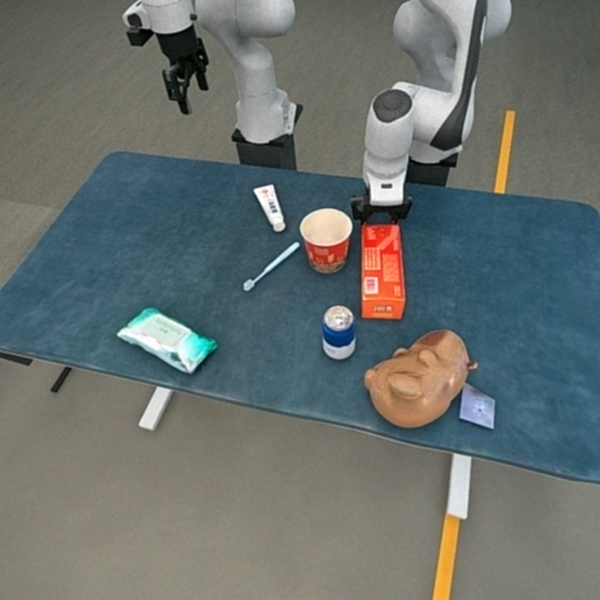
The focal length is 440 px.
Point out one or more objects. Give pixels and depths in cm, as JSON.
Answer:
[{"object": "orange box", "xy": [374, 251], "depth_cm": 100.8}, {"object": "toothpaste tube", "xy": [269, 197], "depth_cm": 118.3}, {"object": "noodle cup", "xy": [332, 241], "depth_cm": 108.1}, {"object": "brown toy", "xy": [444, 369], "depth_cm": 76.7}]

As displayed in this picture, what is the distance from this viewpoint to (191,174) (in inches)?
51.10

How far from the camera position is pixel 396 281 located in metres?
0.953

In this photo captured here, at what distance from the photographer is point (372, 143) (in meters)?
0.826

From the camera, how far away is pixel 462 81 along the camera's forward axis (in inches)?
30.81

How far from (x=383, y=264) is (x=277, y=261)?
253 mm

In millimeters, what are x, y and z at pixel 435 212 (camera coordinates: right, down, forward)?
(347, -225, 1135)

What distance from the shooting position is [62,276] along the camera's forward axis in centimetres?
110.5

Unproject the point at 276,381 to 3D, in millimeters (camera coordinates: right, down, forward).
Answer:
(-47, 165, 895)

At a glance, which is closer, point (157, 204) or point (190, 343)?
point (190, 343)

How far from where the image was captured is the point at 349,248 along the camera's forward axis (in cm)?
108.7

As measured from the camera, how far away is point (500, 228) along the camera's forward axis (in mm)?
1086

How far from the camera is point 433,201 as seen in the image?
1.158m

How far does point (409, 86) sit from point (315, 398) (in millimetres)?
628

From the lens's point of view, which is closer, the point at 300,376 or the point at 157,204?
the point at 300,376

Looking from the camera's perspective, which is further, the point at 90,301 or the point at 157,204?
the point at 157,204

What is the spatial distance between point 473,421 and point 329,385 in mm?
273

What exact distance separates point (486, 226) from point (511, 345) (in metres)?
0.334
